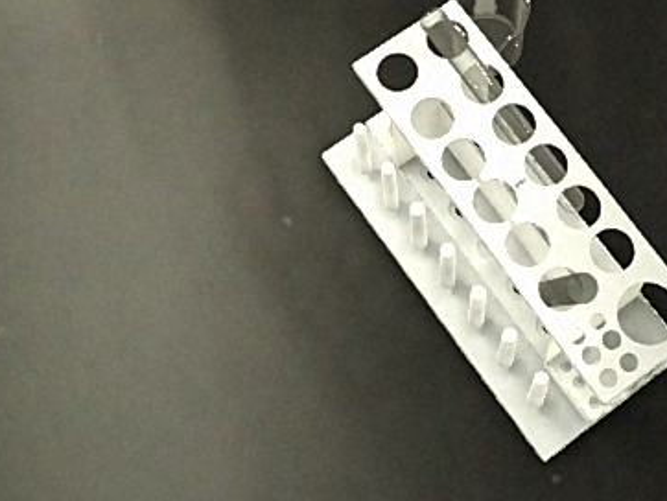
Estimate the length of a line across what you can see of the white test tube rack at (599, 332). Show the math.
Physical size ~ 22.2 cm
Opposite edges: (366, 56), (629, 395)
Size in the image = sqrt((629 - 366)**2 + (395 - 56)**2) = 429 px
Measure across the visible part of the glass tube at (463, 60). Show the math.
Physical size ~ 6.1 cm
Opposite edges: (427, 12), (494, 101)
Size in the image = sqrt((494 - 427)**2 + (101 - 12)**2) = 111 px
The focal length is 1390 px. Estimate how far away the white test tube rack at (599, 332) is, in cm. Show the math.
Distance = focal length * physical size / size in the image = 1390 * 22.2 / 429 = 71.9 cm
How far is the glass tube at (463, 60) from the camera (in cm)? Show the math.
Distance = focal length * physical size / size in the image = 1390 * 6.1 / 111 = 76.4 cm
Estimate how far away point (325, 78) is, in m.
0.847
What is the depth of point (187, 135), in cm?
83.2
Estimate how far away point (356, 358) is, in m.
0.782
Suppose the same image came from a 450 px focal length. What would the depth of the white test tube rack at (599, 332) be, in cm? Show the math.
Distance = focal length * physical size / size in the image = 450 * 22.2 / 429 = 23.3 cm
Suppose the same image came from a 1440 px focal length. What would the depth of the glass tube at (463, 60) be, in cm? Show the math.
Distance = focal length * physical size / size in the image = 1440 * 6.1 / 111 = 79.1 cm
